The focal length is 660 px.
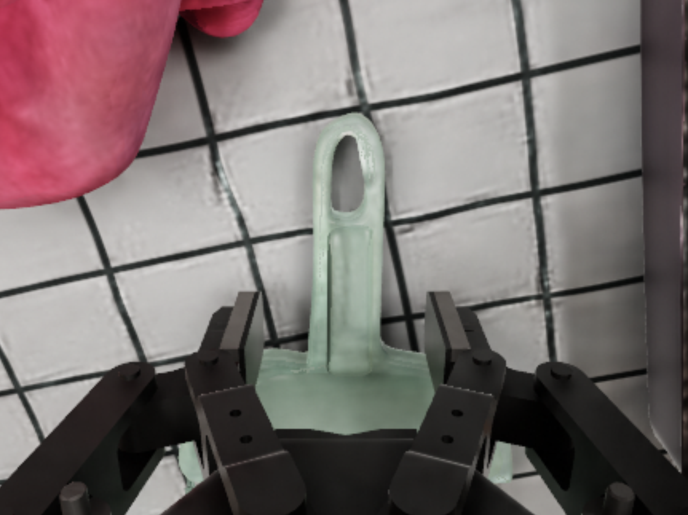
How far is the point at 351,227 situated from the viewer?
0.664 ft

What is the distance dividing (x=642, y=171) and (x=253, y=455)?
0.493 feet

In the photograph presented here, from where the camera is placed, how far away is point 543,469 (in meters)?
0.161

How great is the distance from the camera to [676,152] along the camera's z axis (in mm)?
182

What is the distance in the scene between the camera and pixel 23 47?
0.471 feet

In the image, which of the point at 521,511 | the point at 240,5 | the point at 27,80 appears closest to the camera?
the point at 521,511

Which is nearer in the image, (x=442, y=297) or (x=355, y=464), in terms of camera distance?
(x=355, y=464)

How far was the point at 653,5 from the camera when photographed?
18.0 centimetres

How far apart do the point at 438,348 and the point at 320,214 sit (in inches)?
2.10

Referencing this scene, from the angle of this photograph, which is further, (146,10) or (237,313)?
(237,313)

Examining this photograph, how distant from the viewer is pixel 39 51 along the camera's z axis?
0.142 m

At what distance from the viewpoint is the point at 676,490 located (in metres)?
0.126

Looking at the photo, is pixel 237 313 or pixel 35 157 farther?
pixel 237 313

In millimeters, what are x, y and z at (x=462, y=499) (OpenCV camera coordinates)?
(21, 43, 118)

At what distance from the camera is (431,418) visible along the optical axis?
0.138m

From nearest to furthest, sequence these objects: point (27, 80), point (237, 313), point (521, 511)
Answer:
point (521, 511) < point (27, 80) < point (237, 313)

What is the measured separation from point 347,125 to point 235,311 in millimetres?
63

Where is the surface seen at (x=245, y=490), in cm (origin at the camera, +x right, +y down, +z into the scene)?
(-1.7, 4.0, 11.5)

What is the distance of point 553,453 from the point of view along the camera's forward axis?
164 mm

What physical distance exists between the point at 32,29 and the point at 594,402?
0.149 metres

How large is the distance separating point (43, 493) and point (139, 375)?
4.0 cm

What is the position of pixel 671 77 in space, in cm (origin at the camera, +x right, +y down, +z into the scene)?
(8.8, -4.8, 17.7)

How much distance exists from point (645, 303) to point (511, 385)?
8.5cm
